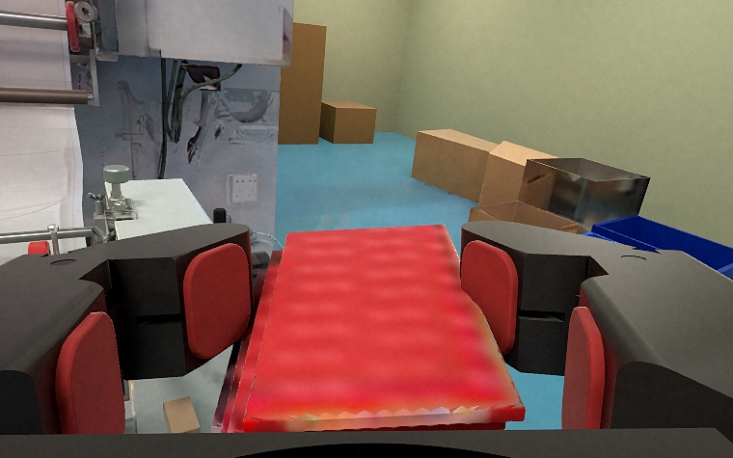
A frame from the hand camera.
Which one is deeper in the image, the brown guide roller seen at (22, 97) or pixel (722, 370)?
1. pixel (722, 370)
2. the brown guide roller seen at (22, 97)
2
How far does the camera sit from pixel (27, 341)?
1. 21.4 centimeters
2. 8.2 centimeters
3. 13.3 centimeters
2
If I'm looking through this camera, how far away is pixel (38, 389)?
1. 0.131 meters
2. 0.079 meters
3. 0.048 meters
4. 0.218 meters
2
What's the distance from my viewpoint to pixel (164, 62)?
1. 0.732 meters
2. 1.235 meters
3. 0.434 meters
2
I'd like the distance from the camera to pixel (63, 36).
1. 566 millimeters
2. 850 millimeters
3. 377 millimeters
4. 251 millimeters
2
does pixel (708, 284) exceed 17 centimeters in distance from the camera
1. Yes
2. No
2
